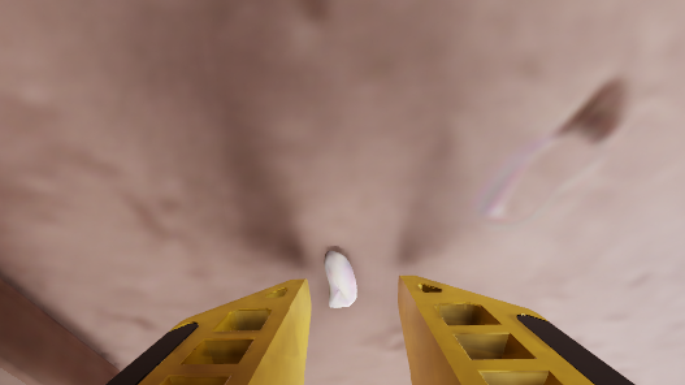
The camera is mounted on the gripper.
Find the depth of pixel x=306, y=203.
a) 9.1 cm
b) 14.4 cm
c) 36.4 cm
d) 22.9 cm
a) 9.1 cm
Which object, pixel x=592, y=35 or the small white scrap @ x=339, y=290, has more distance to the camera?
a) the small white scrap @ x=339, y=290
b) pixel x=592, y=35
a) the small white scrap @ x=339, y=290
How far away does pixel x=438, y=232 sit from the point where this was shot?
a) 17.5 cm
b) 32.3 cm
c) 5.1 cm
d) 9.4 cm
d) 9.4 cm
